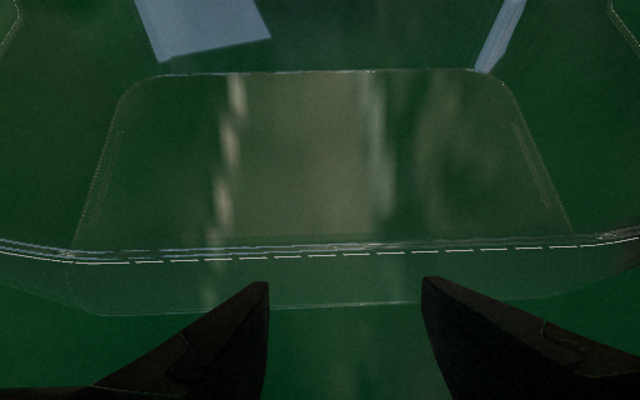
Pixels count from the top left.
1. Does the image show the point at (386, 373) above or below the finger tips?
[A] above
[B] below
B
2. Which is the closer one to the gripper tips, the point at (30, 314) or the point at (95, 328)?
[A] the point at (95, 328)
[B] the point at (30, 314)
A
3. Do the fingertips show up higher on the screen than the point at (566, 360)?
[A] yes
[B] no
A
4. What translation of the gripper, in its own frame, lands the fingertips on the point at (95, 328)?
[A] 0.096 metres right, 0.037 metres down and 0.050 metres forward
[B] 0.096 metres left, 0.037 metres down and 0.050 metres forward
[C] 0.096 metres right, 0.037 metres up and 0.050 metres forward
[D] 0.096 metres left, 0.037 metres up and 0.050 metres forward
B
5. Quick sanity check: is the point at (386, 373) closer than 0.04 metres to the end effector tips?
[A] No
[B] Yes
A
